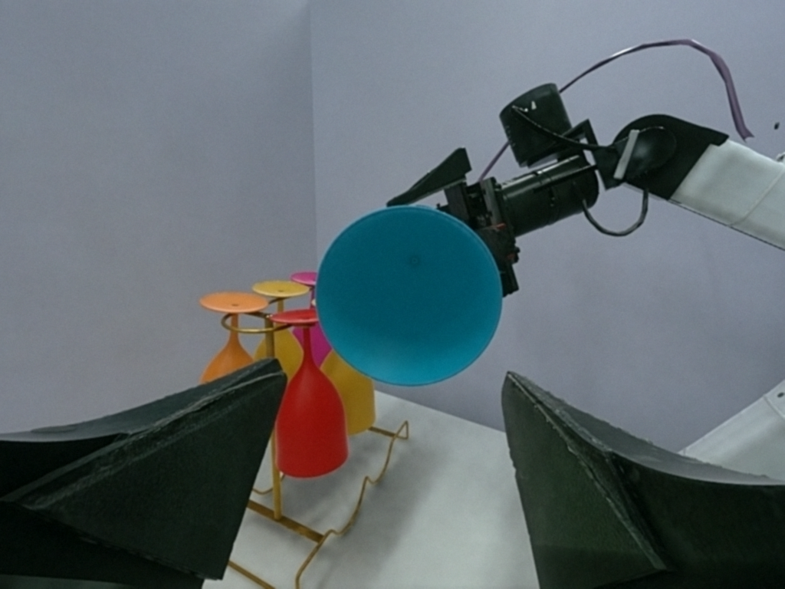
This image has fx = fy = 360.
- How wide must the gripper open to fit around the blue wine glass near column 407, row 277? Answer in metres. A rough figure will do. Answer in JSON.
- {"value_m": 0.08}
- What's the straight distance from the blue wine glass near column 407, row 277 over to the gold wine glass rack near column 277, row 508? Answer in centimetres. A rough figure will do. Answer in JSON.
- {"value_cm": 40}
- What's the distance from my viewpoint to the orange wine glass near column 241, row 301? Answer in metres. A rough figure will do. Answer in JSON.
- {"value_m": 0.45}
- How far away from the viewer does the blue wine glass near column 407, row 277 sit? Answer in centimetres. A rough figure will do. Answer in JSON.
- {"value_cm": 26}
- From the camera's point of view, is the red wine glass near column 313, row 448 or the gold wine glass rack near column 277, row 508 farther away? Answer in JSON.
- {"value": "gold wine glass rack"}
